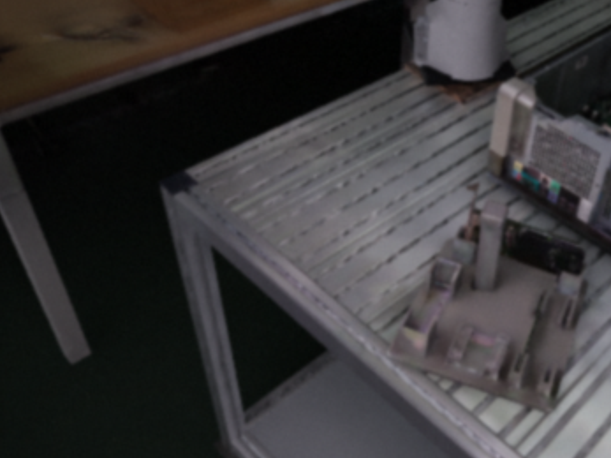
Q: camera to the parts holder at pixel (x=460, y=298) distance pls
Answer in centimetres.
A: 91.3 centimeters
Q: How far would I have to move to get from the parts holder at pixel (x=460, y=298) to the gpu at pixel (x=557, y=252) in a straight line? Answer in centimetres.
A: 14.0 centimeters
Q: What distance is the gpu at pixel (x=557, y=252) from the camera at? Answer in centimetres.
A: 87.7 centimeters
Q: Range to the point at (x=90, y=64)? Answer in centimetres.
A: 150.0 centimeters
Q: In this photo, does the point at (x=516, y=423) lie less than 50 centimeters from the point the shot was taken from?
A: No
